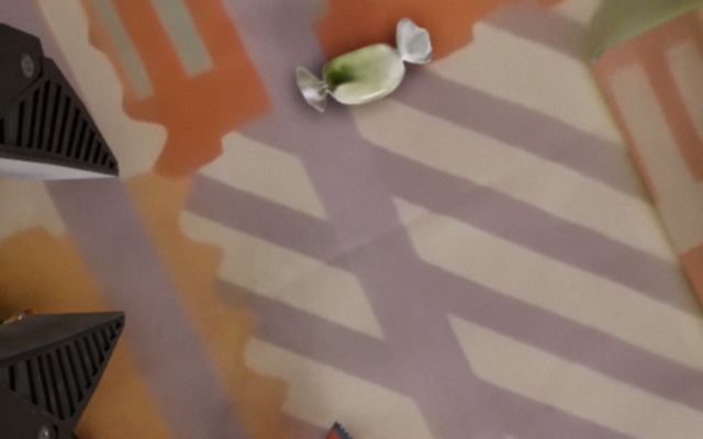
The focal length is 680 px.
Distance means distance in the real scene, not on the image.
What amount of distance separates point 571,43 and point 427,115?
0.06m

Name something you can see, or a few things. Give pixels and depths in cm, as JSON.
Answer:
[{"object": "twist wrapped candy", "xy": [366, 78], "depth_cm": 24.2}]

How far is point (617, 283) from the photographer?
0.863ft

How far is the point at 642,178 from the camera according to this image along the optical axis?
10.36 inches

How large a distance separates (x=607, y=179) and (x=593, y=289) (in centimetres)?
4.3

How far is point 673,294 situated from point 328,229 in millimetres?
137

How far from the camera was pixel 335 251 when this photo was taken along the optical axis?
25.6cm

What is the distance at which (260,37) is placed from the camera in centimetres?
25.4

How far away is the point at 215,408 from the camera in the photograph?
254 millimetres

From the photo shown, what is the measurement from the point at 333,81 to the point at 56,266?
0.401 feet

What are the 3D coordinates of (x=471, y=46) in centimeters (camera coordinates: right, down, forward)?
(4.6, -6.6, 25.9)

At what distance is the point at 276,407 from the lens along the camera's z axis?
0.26 m

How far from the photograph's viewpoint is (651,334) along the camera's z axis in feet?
0.87

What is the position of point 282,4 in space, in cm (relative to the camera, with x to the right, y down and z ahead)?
(-2.6, -8.0, 25.4)

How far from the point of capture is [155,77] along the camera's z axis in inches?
9.90
